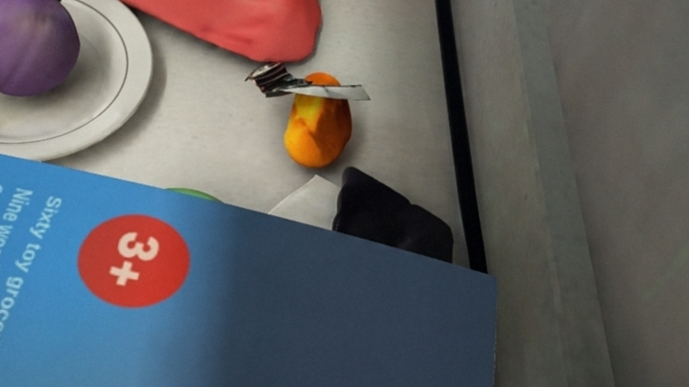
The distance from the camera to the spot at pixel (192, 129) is 50.9 centimetres.
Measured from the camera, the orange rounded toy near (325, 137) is 49.4 centimetres away.
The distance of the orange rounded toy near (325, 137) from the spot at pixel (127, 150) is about 11.8 centimetres.
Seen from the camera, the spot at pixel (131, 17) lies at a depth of 53.4 centimetres.
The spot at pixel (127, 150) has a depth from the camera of 49.0 centimetres.
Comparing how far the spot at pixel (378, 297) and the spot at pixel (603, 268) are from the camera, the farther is the spot at pixel (603, 268).
